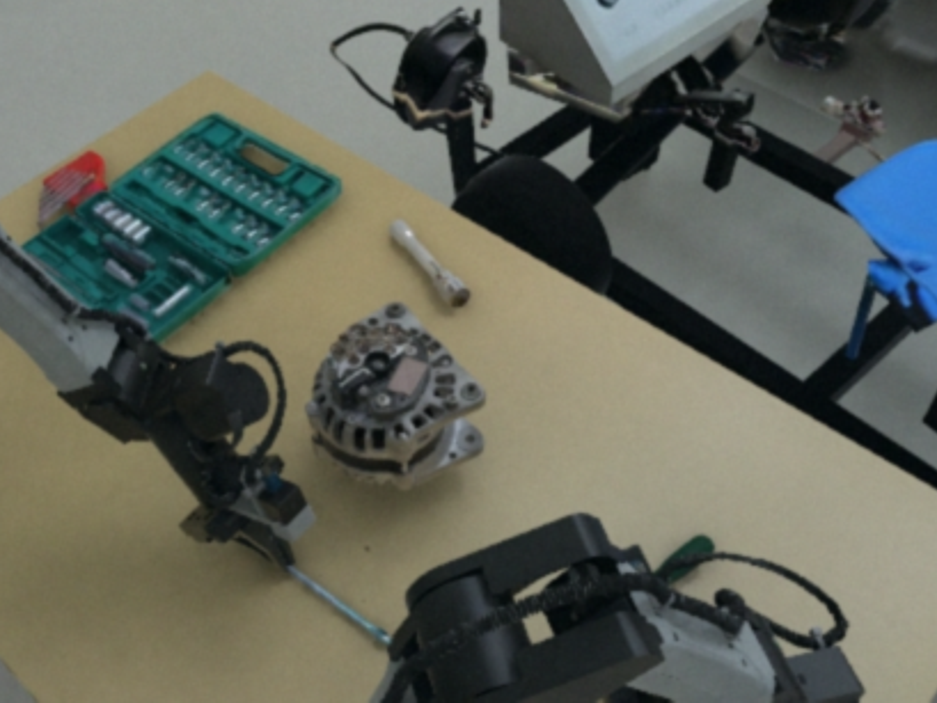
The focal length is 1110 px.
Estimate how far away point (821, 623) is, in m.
1.019
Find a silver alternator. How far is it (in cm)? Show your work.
Pixel: (402, 436)
Edge pixels: (329, 349), (446, 470)
Size in the image = sqrt((446 - 329)^2 + (470 - 349)^2) = 168 px
True size ≈ 16.9 cm
Depth = focal length * true size / size in the image = 1110 * 16.9 / 168 = 111.7 cm
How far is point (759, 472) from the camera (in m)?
1.131
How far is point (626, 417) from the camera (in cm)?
118.8
